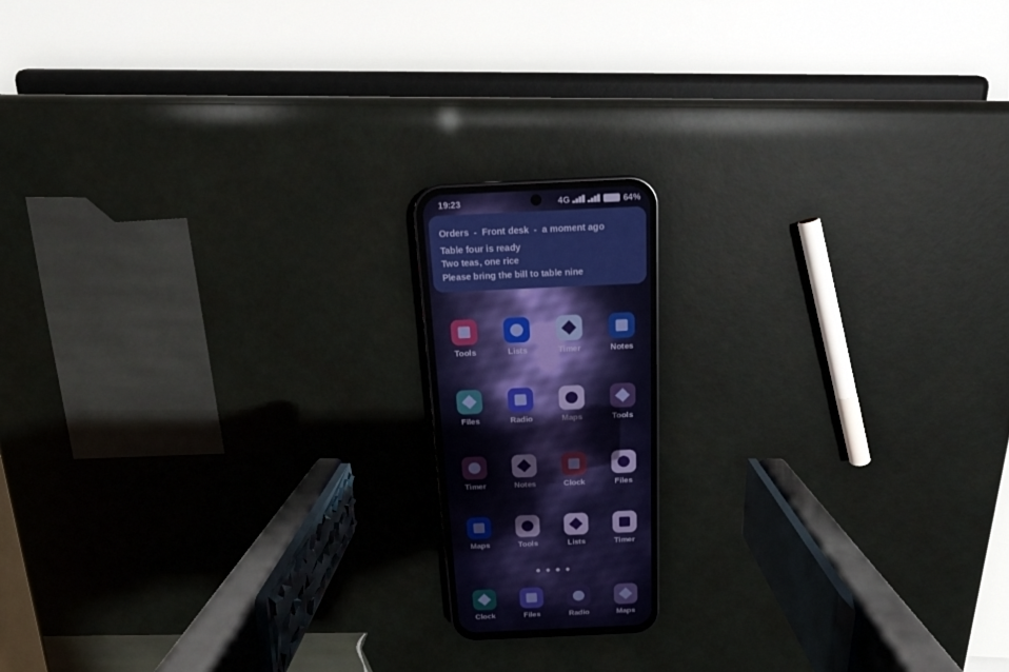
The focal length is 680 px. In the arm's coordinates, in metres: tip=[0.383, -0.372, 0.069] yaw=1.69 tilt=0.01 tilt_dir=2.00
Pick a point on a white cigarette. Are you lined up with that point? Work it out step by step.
White cigarette: at (811, 234)
Where the gripper would land: (545, 403)
Error right in the picture ≈ 0.083 m
Error up in the picture ≈ 0.056 m
Picture right, in the arm's axes = (cos(yaw), sin(yaw)) = (cos(1.69), sin(1.69)) = (-0.119, 0.993)
Picture up, in the arm's axes = (-sin(yaw), cos(yaw)) = (-0.993, -0.119)
Move = error right * picture right + error up * picture up = 0.083 * (-0.119, 0.993) + 0.056 * (-0.993, -0.119) = (-0.065, 0.076) m
Target = tip + move = (0.383, -0.372) + (-0.065, 0.076) = (0.318, -0.296) m
Length of the move = sqrt((-0.065)^2 + 0.076^2) = 0.100 m
Lined up (within 0.02 m)? 0.100 >= 0.02, so no
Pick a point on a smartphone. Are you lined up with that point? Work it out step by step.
Smartphone: at (566, 307)
Where the gripper would land: (545, 403)
Error right in the picture ≈ 0.006 m
Error up in the picture ≈ 0.034 m
Picture right, in the arm's axes = (cos(yaw), sin(yaw)) = (cos(1.69), sin(1.69)) = (-0.119, 0.993)
Picture up, in the arm's axes = (-sin(yaw), cos(yaw)) = (-0.993, -0.119)
Move = error right * picture right + error up * picture up = 0.006 * (-0.119, 0.993) + 0.034 * (-0.993, -0.119) = (-0.034, 0.002) m
Target = tip + move = (0.383, -0.372) + (-0.034, 0.002) = (0.349, -0.370) m
Length of the move = sqrt((-0.034)^2 + 0.002^2) = 0.034 m
Lined up (within 0.02 m)? 0.034 >= 0.02, so no
